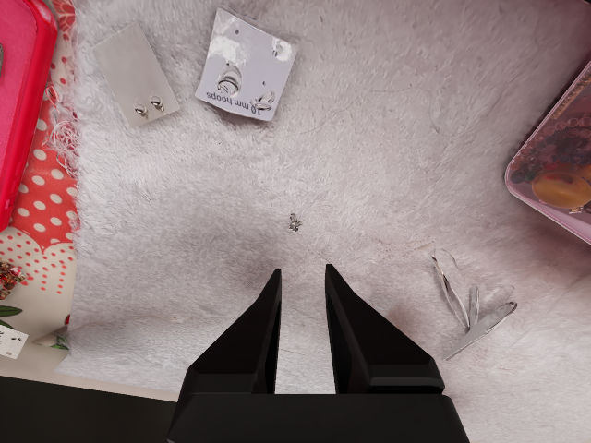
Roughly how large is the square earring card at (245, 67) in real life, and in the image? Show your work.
Physical size ≈ 3.9 cm
Edge pixels: (207, 53), (286, 82)
Size in pixels = √((286 - 207)² + (82 - 53)²) = 84 px
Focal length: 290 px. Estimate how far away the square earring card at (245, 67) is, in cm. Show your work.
Depth = focal length · physical size / size in pixels = 290 · 3.9 / 84 = 13.5 cm
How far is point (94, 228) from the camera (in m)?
0.190
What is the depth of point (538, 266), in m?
0.219
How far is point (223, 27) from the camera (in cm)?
13.2
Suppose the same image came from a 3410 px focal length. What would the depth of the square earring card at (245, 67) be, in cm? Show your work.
Depth = focal length · physical size / size in pixels = 3410 · 3.9 / 84 = 158.3 cm
